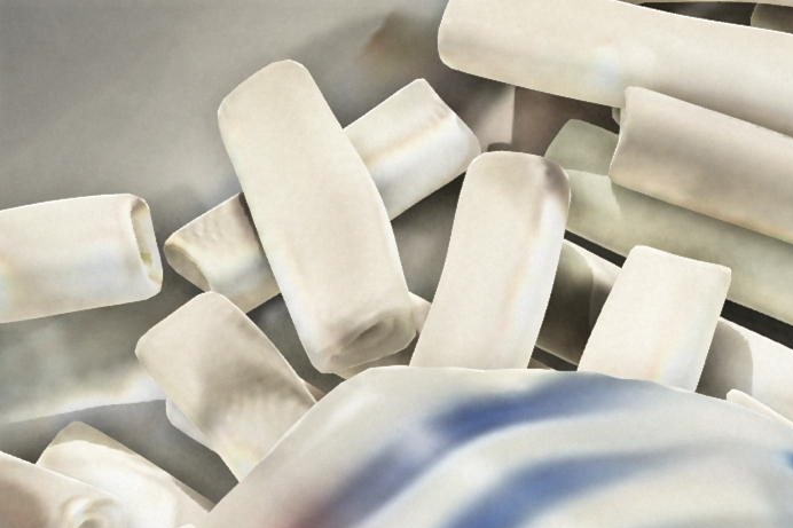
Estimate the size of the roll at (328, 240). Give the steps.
Physical size ~ 5.6 cm
Edges: (263, 68), (374, 360)
Apparent size = sqrt((374 - 263)**2 + (360 - 68)**2) = 312 px
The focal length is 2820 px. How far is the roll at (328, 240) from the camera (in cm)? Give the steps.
Distance from the camera = focal length * physical size / apparent size = 2820 * 5.6 / 312 = 50.6 cm
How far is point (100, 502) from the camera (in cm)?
47.8
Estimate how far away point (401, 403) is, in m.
0.441
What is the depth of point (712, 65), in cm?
50.0
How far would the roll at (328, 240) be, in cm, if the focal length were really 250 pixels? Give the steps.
Distance from the camera = focal length * physical size / apparent size = 250 * 5.6 / 312 = 4.5 cm
